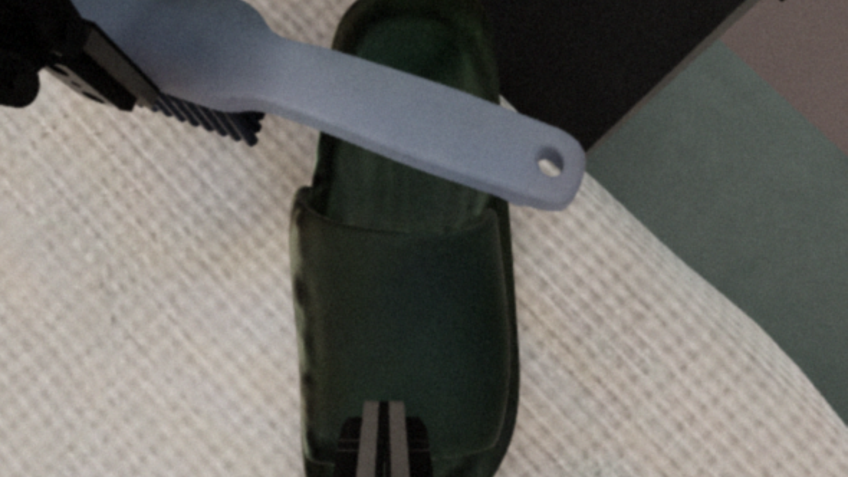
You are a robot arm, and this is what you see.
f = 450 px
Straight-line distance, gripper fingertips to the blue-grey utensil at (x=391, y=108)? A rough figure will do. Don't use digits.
Four inches.
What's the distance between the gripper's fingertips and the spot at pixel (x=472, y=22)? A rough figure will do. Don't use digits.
Eight inches.
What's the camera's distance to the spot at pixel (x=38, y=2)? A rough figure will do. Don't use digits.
Four inches.
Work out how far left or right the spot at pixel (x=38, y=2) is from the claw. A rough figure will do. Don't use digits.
Three inches left.
